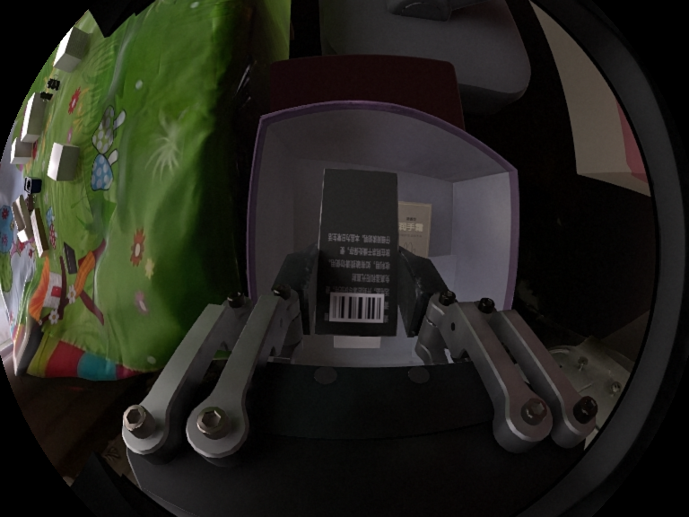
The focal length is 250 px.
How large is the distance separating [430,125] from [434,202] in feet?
0.477

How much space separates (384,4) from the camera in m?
0.356

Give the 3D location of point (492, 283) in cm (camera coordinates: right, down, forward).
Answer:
(16.2, 2.7, 23.6)

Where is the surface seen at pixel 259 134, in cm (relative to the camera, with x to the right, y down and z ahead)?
(-6.5, -9.6, 16.6)

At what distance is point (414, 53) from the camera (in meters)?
0.395

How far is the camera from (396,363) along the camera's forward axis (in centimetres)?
33.5

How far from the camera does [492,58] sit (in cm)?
38.6

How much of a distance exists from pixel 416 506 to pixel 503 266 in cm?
24.9

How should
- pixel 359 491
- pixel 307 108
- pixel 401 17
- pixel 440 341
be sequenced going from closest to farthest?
pixel 359 491 → pixel 440 341 → pixel 307 108 → pixel 401 17

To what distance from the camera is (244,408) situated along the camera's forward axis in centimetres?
3.1

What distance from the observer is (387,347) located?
1.159 ft

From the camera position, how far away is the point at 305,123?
18.9cm

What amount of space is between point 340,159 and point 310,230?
9.8 cm

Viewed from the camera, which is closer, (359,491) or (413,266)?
(359,491)

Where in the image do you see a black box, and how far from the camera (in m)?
(365, 234), 0.111 m

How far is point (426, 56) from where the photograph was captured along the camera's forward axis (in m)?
0.397

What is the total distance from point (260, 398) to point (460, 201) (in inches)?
12.58

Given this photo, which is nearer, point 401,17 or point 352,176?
point 352,176
